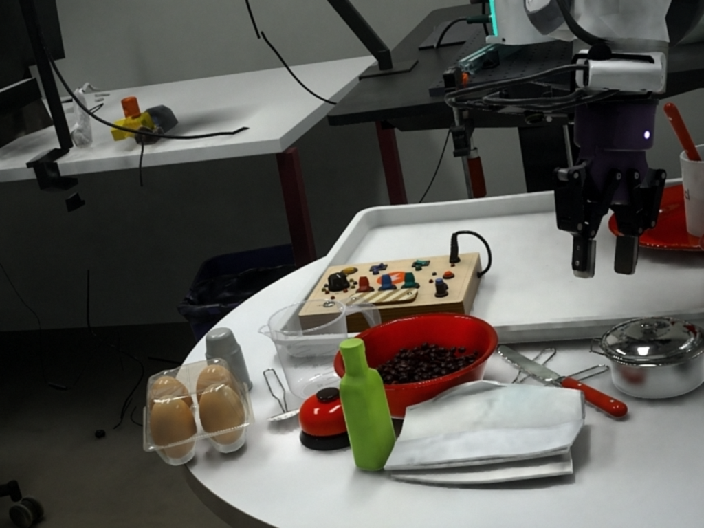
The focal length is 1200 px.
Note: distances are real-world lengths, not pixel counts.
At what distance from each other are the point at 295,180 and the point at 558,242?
101.9 centimetres

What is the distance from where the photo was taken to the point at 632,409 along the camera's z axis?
3.595ft

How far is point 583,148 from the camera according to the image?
3.670 ft

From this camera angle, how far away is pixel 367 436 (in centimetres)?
106.4

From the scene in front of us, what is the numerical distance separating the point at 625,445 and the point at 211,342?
1.491ft

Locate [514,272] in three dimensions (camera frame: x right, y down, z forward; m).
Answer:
(0.197, 0.010, 1.451)

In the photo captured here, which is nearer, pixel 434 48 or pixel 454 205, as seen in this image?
pixel 454 205

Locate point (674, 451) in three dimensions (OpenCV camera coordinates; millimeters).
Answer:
(274, 159, 1015)

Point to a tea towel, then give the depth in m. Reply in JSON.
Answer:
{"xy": [436, 442], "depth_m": 1.056}

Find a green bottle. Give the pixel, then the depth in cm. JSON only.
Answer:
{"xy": [355, 404], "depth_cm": 105.6}

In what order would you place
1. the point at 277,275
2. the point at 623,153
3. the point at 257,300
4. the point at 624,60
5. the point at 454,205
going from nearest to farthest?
the point at 624,60, the point at 623,153, the point at 257,300, the point at 454,205, the point at 277,275

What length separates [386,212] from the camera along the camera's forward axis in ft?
5.618

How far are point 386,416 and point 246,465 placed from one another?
152mm

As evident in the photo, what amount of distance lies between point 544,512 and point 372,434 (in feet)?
0.578

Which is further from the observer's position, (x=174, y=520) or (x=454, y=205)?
(x=174, y=520)

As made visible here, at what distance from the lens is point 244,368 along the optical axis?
1.284 m

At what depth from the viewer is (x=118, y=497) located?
8.738 feet

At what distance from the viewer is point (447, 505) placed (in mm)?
1002

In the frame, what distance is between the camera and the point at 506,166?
3.117 m
